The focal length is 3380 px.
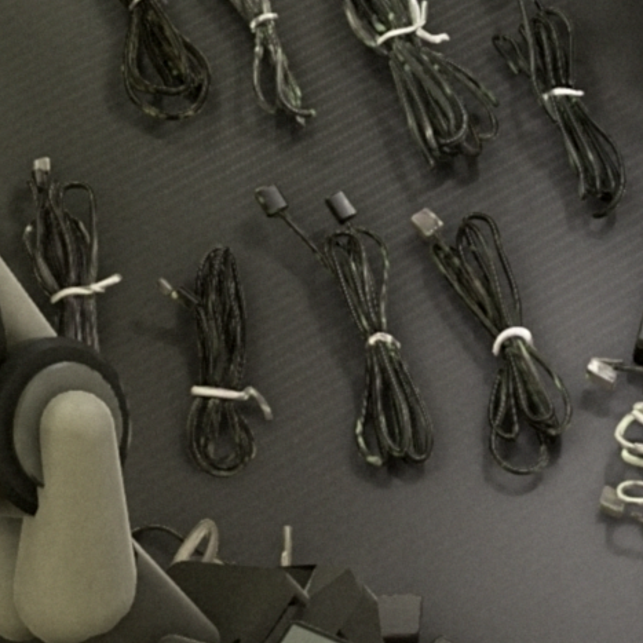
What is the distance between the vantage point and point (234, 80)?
1523mm

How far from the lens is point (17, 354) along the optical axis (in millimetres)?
1055

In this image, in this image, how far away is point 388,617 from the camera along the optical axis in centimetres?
135.5

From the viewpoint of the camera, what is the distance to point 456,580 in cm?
140.9

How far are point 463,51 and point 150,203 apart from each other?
0.532 ft

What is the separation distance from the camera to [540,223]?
4.894 ft

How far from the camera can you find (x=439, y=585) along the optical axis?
4.619 ft

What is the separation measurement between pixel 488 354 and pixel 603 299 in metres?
0.058

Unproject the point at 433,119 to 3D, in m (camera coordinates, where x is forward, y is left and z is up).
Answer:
(1.507, -0.050, 0.090)

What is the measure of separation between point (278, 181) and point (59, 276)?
0.375 ft

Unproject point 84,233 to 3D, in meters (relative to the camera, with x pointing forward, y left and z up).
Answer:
(1.467, 0.103, 0.038)

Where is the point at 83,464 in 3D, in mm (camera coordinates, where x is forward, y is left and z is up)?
(1049, 74, -44)

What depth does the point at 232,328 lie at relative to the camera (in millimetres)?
1448

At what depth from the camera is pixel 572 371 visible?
1.457 metres

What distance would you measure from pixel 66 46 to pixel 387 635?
1.110ft

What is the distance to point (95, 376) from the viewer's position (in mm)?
1067
